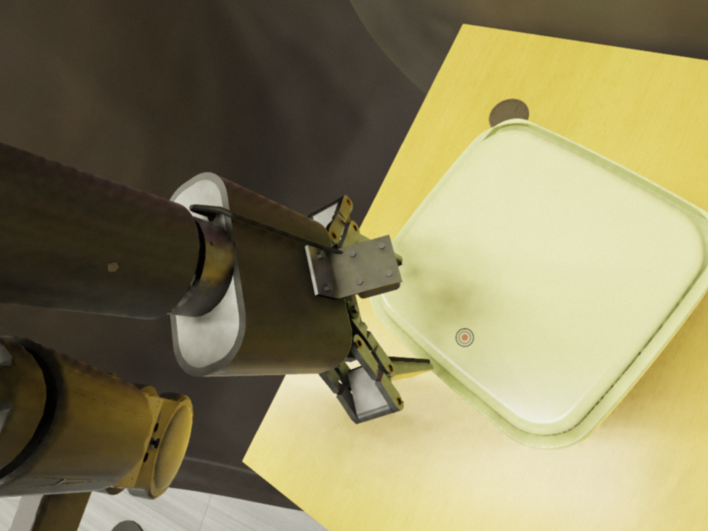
Q1. Need depth of the pale green garbage bin at (538, 213) from the camera. Tell me briefly.
A1. The pale green garbage bin at (538, 213) sits about 38.7 cm away.

Q2. Need depth of the spot at (215, 73) from the camera. Tell me briefly.
A2. The spot at (215, 73) sits about 83.5 cm away.

Q3. Need depth of the spot at (395, 219) from the camera. Tell me briefly.
A3. The spot at (395, 219) sits about 78.0 cm away.

Q4. Need depth of the spot at (451, 512) from the camera. Tell me briefly.
A4. The spot at (451, 512) sits about 63.1 cm away.

Q5. Need depth of the spot at (639, 508) from the camera. Tell me briefly.
A5. The spot at (639, 508) sits about 54.6 cm away.

Q6. Need depth of the spot at (414, 239) from the camera. Tell me briefly.
A6. The spot at (414, 239) sits about 42.8 cm away.

Q7. does the camera sit more than 33 cm from the spot at (310, 443)
True or false?
A7. true

